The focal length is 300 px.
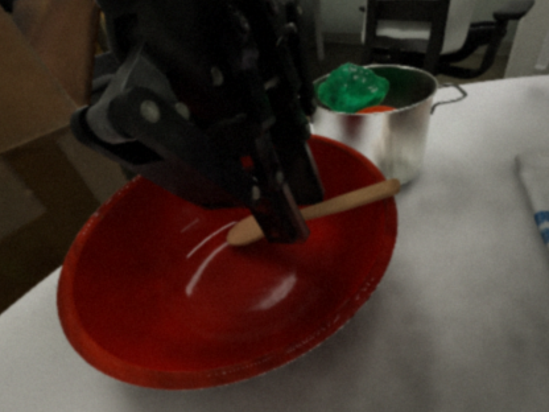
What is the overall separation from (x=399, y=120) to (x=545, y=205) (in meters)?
0.104

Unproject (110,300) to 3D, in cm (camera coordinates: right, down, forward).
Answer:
(-7.9, 4.5, 15.4)

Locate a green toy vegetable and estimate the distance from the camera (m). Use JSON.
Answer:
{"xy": [354, 91], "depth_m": 0.218}

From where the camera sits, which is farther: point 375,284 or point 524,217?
point 524,217

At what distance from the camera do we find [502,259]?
16.8 cm

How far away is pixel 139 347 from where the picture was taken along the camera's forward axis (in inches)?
5.35

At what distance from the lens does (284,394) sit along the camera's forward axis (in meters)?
0.142

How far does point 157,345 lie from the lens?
0.147 meters

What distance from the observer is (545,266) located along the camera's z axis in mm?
160

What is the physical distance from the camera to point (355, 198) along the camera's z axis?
0.150 metres

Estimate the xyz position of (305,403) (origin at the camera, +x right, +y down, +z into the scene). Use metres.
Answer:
(0.014, 0.086, 0.137)

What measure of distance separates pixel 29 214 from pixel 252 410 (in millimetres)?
353

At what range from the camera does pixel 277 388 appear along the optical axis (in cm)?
14.4

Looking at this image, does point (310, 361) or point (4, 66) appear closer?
point (310, 361)

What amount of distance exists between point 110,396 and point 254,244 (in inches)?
4.18

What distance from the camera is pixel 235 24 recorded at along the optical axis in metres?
0.096

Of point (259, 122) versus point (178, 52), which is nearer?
point (178, 52)

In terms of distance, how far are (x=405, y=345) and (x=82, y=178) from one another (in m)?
0.397

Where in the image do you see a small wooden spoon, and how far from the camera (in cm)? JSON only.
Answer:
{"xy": [393, 186], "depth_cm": 13.8}
